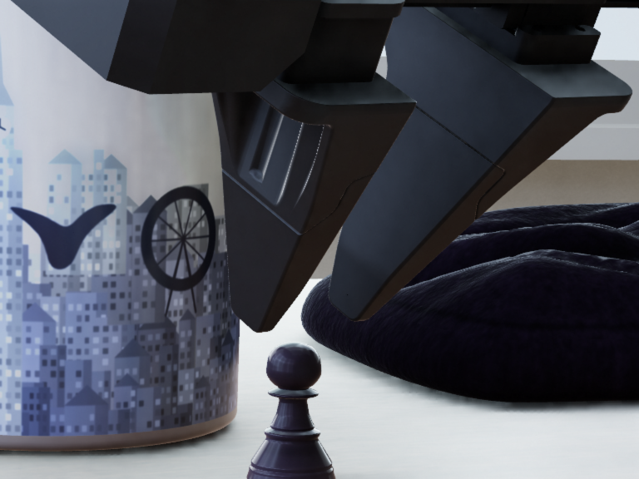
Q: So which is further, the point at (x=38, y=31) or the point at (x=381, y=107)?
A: The point at (x=38, y=31), it's more distant.
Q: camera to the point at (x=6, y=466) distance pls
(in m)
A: It's about 0.528 m away.
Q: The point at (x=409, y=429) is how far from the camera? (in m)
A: About 0.584 m from the camera.
